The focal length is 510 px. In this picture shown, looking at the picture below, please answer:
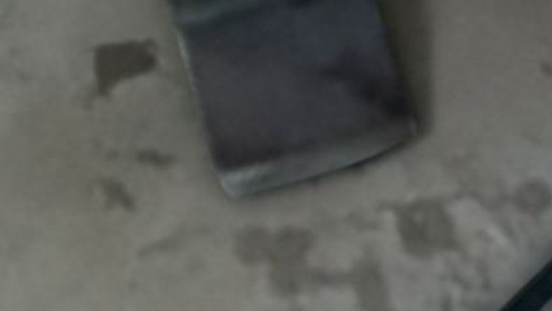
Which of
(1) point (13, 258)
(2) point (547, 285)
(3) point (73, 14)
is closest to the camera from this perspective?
(2) point (547, 285)

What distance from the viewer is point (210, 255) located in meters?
0.249

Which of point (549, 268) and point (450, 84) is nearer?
point (549, 268)

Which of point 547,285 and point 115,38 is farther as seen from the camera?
point 115,38

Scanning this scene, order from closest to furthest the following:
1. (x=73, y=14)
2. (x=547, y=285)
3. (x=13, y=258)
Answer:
(x=547, y=285) → (x=13, y=258) → (x=73, y=14)

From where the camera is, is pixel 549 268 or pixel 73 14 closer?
pixel 549 268

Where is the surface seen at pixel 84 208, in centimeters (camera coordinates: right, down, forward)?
(-9.6, 2.6, 25.5)

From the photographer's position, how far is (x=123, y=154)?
0.259m

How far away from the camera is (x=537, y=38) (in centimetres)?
26.2

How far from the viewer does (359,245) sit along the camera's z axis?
248 millimetres

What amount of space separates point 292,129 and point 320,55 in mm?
37

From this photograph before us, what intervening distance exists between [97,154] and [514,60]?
0.218 m

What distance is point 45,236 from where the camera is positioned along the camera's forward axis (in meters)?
0.253

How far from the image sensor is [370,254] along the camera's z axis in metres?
0.247

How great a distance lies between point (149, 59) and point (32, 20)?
69 mm

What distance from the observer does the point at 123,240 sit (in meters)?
0.252

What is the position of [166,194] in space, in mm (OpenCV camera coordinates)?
(-55, 19, 255)

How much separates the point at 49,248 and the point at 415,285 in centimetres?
17.9

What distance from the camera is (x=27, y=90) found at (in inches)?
10.46

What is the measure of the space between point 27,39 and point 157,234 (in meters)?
0.128

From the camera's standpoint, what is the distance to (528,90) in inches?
10.15

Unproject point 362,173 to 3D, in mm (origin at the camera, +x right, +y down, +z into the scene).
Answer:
(43, 9, 254)

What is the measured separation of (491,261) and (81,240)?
0.651ft
